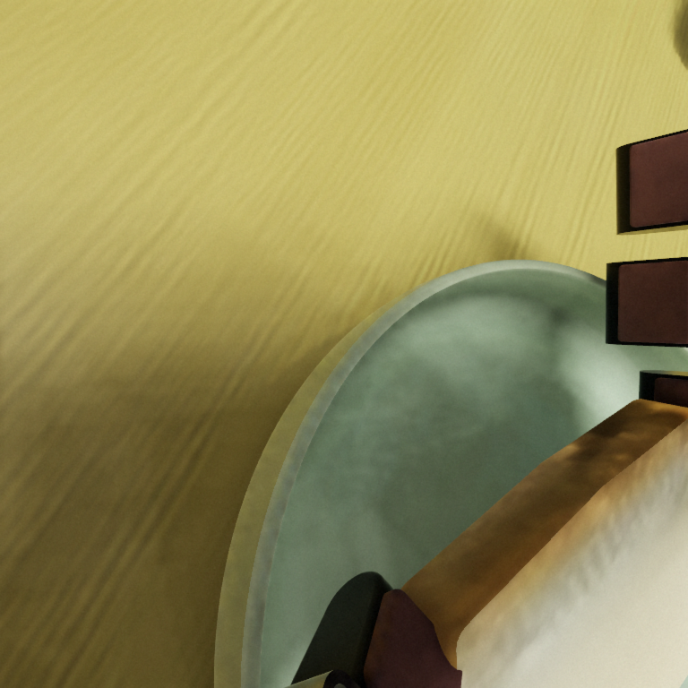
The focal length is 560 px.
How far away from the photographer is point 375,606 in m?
0.105

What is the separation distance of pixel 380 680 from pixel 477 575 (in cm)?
3.3

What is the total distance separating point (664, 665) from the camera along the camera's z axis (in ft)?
0.565

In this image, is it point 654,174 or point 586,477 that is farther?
point 654,174

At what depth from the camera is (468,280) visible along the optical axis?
0.172 metres

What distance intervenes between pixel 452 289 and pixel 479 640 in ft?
0.336

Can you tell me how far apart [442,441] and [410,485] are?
0.75 inches

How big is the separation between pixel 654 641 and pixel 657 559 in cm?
2.8

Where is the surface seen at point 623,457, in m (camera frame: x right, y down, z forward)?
(0.070, 0.028, 0.141)

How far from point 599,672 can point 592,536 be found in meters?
0.042

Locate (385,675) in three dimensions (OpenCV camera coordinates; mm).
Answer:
(7, 55, 93)

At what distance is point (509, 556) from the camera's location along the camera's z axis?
0.119 metres

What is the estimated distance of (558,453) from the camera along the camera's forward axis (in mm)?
148

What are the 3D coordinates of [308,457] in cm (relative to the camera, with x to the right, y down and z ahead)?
(-1.0, 3.1, 15.4)

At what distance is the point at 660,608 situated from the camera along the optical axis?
6.49 inches

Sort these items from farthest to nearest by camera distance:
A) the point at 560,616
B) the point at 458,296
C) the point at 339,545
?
the point at 458,296 → the point at 339,545 → the point at 560,616

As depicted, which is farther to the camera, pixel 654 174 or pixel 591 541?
pixel 654 174

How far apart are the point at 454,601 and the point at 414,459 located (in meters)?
0.064

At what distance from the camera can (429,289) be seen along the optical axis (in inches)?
5.98

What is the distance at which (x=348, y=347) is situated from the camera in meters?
0.139

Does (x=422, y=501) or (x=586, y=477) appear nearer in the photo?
(x=586, y=477)

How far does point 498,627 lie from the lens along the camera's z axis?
0.375 feet

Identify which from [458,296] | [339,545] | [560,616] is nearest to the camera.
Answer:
[560,616]
